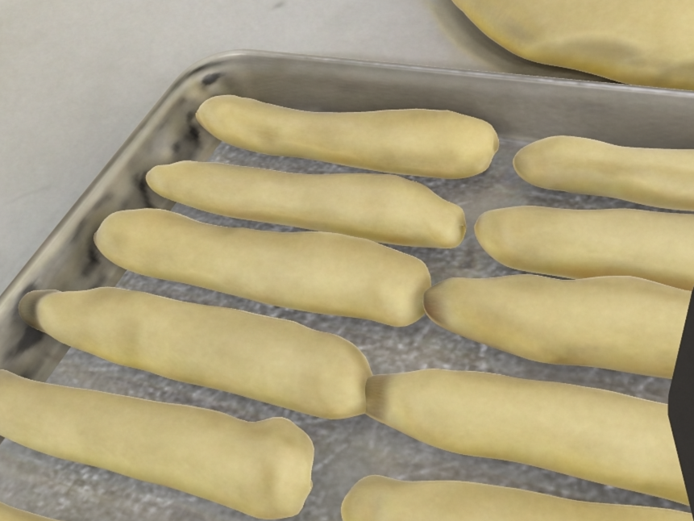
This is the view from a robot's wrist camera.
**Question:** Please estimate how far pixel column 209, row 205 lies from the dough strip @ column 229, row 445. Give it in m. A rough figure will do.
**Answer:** 0.14

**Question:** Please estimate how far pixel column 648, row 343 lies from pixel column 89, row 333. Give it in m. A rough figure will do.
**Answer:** 0.20

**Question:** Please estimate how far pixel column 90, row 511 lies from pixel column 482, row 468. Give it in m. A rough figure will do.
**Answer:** 0.14

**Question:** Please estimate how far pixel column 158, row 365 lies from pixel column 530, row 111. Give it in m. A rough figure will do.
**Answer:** 0.20

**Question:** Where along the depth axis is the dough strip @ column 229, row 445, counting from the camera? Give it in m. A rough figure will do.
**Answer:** 0.31

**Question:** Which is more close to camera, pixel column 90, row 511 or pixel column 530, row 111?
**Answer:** pixel column 90, row 511

